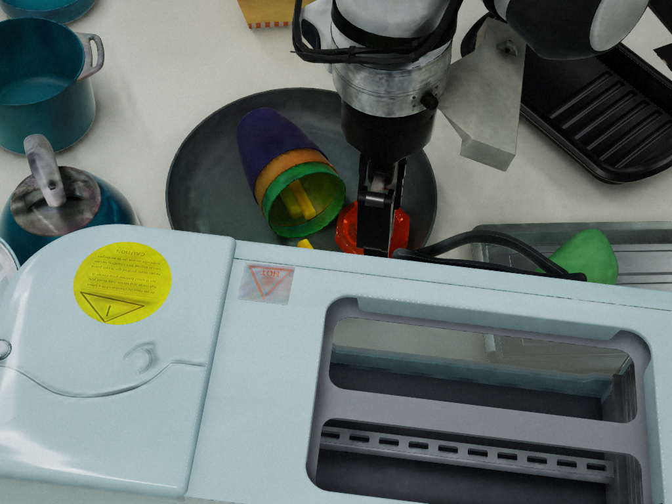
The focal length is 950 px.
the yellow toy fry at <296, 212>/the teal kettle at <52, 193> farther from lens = The yellow toy fry.
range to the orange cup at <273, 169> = 83.9 centimetres.
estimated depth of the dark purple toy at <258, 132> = 87.3 centimetres.
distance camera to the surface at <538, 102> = 99.4 centimetres.
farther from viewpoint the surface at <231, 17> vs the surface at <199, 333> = The surface at <231, 17>.
